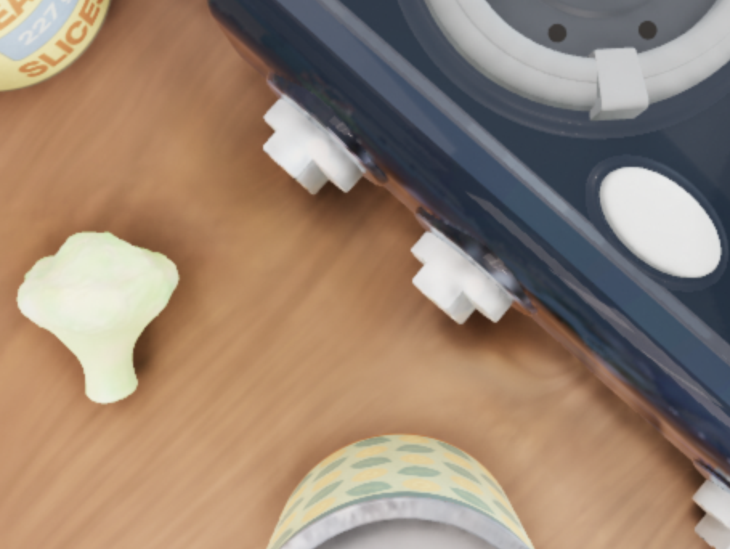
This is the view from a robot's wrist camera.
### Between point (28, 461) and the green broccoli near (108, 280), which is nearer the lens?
green broccoli near (108, 280)

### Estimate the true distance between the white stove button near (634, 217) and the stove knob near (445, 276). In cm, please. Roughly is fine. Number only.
4

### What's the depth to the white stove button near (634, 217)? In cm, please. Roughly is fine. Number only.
14

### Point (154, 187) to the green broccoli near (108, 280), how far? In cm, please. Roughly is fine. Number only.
4

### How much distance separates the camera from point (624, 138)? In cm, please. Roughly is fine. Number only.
15

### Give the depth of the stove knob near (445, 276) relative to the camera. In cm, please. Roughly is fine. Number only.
16

